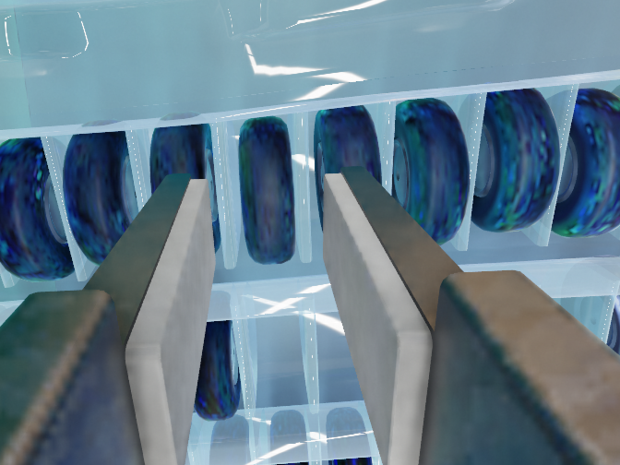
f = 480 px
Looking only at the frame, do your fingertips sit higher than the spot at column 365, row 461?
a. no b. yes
b
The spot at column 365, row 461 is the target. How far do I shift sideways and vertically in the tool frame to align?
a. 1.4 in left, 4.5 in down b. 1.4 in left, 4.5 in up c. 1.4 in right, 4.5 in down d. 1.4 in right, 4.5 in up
c
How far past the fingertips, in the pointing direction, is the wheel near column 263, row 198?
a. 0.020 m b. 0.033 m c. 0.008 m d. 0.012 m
b
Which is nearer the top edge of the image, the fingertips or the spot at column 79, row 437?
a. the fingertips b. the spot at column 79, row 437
a
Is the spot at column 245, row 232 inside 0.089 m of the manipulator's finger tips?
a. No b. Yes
b
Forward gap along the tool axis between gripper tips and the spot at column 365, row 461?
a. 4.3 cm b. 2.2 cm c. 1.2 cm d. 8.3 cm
a
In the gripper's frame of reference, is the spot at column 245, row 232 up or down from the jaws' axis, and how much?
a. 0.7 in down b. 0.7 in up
a
